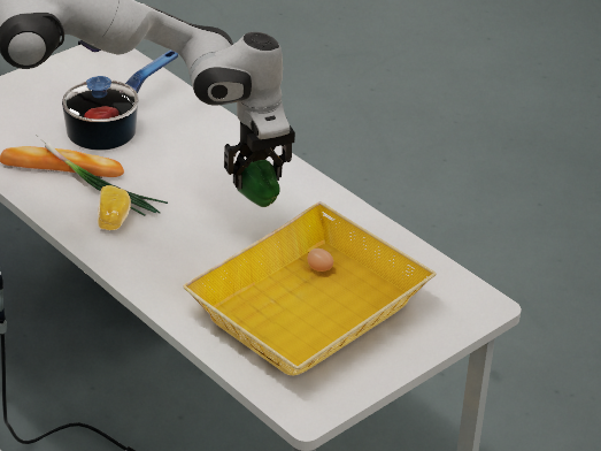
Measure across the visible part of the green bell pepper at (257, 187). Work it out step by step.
Actual span ≈ 8.5 cm
Edge pixels: (248, 200), (273, 167)
Span in the image = √((273 - 248)² + (200 - 167)²) = 41 px
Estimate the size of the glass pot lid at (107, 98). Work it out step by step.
Actual span ≈ 17.4 cm
Edge pixels: (62, 98), (138, 98)
Span in the image = 138 - 62 = 76 px
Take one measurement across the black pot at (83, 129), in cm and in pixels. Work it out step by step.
Actual span ≈ 16.1 cm
Edge pixels: (65, 130), (136, 127)
Span in the image = √((136 - 65)² + (130 - 127)²) = 71 px
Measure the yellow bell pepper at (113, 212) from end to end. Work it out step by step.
Actual span ≈ 9.2 cm
Edge pixels: (111, 229), (117, 187)
Span in the image = √((117 - 111)² + (229 - 187)²) = 42 px
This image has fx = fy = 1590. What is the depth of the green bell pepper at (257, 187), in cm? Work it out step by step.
Depth = focal length × actual span / span in the image = 1590 × 8.5 / 41 = 329.6 cm
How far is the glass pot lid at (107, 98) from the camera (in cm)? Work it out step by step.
Depth = focal length × actual span / span in the image = 1590 × 17.4 / 76 = 364.0 cm
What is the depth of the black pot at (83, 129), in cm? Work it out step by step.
Depth = focal length × actual span / span in the image = 1590 × 16.1 / 71 = 360.5 cm
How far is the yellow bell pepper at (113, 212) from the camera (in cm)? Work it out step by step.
Depth = focal length × actual span / span in the image = 1590 × 9.2 / 42 = 348.3 cm
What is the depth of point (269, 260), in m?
3.249
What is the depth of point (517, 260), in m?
4.519
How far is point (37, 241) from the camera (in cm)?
456.8
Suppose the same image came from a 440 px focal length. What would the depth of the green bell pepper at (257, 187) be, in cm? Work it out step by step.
Depth = focal length × actual span / span in the image = 440 × 8.5 / 41 = 91.2 cm
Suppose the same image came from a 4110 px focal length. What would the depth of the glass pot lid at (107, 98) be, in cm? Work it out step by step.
Depth = focal length × actual span / span in the image = 4110 × 17.4 / 76 = 941.0 cm
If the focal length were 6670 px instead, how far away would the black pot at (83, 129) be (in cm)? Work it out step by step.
Depth = focal length × actual span / span in the image = 6670 × 16.1 / 71 = 1512.5 cm
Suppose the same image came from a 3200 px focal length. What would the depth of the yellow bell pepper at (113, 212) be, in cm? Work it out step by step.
Depth = focal length × actual span / span in the image = 3200 × 9.2 / 42 = 701.0 cm
